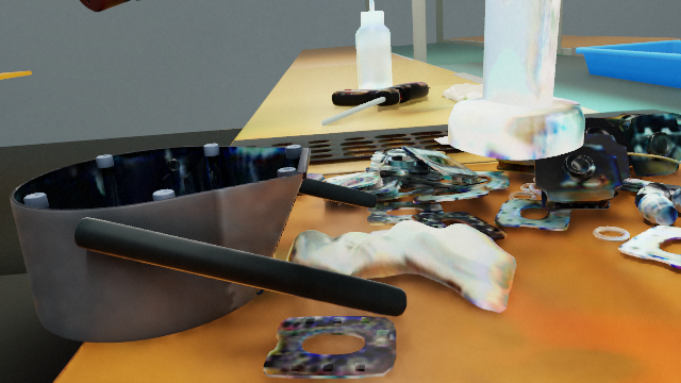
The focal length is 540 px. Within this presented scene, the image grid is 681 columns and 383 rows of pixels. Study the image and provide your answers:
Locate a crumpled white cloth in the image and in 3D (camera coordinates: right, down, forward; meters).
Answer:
(364,254), at (0.012, 0.031, 0.268)

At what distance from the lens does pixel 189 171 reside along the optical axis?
1.090ft

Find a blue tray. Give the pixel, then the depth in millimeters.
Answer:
[617, 57], 1118 millimeters

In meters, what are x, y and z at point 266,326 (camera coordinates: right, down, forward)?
(-0.033, 0.059, 0.237)

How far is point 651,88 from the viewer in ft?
3.19

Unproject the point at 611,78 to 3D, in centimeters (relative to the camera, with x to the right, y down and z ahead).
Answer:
(58.3, -24.4, 116.2)

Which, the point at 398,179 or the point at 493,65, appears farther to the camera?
the point at 398,179

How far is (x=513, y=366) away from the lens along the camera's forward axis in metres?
0.20

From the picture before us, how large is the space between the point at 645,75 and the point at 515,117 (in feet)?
3.11

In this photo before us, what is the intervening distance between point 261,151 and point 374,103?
488 millimetres

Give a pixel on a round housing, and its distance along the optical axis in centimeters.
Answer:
[219,231], 23.5 centimeters

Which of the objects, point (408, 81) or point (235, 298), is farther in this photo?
point (408, 81)

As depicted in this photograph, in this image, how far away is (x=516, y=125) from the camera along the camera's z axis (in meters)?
0.26

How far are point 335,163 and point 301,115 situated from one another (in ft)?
1.06

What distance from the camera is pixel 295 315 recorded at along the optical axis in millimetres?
244

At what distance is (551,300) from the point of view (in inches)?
9.48

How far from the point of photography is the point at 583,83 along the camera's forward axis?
1.11m

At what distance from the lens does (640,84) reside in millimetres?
1036

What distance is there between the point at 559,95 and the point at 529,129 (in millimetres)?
798
